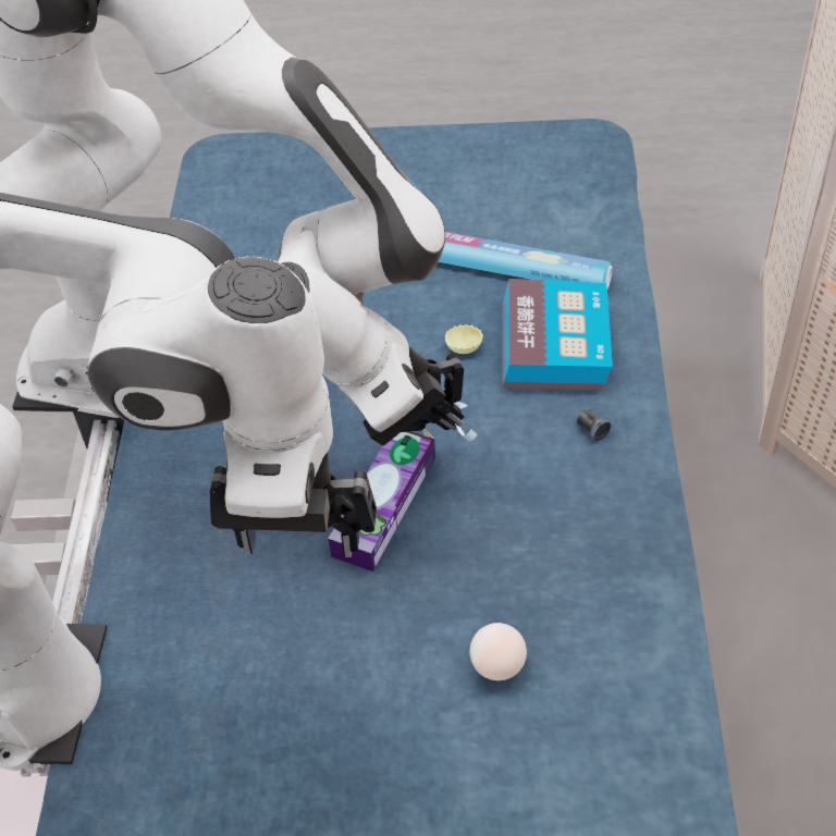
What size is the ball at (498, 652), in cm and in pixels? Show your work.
Actual span ≈ 6.2 cm
Endpoints: (498, 622), (498, 680)
Span in pixels = 680 - 622 = 58 px
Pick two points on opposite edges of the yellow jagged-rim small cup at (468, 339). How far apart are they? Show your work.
Actual span ≈ 5.0 cm
Endpoints: (445, 339), (482, 339)
Span in pixels = 482 - 445 = 37 px
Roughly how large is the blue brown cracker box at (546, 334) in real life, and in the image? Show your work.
Actual span ≈ 14.7 cm
Endpoints: (502, 334), (610, 334)
Span in pixels = 610 - 502 = 108 px
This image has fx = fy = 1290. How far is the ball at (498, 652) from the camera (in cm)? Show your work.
Distance from the camera = focal length * actual span / span in pixels = 1290 * 6.2 / 58 = 137.9 cm
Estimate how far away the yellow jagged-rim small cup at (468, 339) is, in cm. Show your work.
Distance from the camera = focal length * actual span / span in pixels = 1290 * 5.0 / 37 = 174.3 cm
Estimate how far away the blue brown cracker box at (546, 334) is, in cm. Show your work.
Distance from the camera = focal length * actual span / span in pixels = 1290 * 14.7 / 108 = 175.6 cm
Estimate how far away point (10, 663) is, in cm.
129.2
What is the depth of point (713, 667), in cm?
225.3
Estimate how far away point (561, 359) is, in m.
1.667
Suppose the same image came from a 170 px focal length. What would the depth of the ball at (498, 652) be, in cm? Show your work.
Distance from the camera = focal length * actual span / span in pixels = 170 * 6.2 / 58 = 18.2 cm
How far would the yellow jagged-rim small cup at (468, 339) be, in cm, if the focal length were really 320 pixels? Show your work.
Distance from the camera = focal length * actual span / span in pixels = 320 * 5.0 / 37 = 43.2 cm
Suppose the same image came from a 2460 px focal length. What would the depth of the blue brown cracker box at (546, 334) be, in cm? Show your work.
Distance from the camera = focal length * actual span / span in pixels = 2460 * 14.7 / 108 = 334.8 cm
